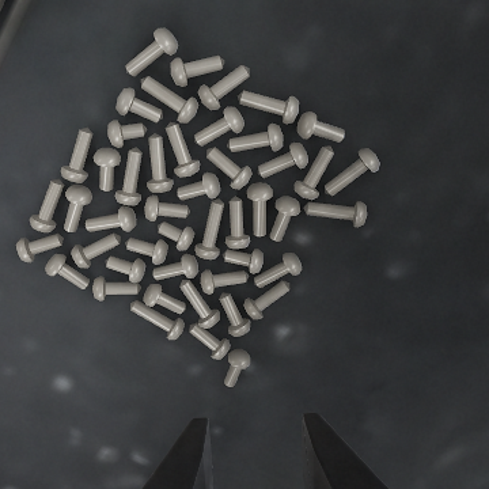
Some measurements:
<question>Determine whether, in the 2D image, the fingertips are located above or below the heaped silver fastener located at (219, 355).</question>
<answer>Below.</answer>
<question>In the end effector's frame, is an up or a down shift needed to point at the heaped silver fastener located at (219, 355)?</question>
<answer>Up.</answer>
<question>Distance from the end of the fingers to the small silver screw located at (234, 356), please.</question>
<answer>17 millimetres.</answer>
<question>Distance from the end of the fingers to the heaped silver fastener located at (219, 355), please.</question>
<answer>18 millimetres.</answer>
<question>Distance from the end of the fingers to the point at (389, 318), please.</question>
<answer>36 millimetres.</answer>
